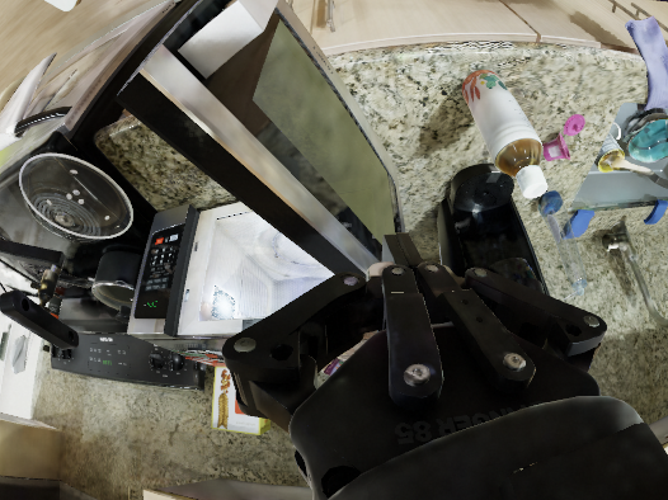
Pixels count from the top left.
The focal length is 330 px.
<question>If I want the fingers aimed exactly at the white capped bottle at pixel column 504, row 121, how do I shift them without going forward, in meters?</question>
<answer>0.171 m to the right, then 0.067 m up</answer>
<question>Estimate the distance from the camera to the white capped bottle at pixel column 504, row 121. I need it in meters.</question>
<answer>0.335 m</answer>
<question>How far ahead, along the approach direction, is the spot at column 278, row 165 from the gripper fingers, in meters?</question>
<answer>0.052 m</answer>
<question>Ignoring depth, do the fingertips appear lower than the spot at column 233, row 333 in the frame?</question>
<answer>no</answer>
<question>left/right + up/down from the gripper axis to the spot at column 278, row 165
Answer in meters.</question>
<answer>0.064 m to the left, then 0.035 m up</answer>
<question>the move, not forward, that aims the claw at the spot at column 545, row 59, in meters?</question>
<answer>0.281 m to the right, then 0.171 m up</answer>
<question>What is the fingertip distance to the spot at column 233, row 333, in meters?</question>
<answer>0.378 m</answer>
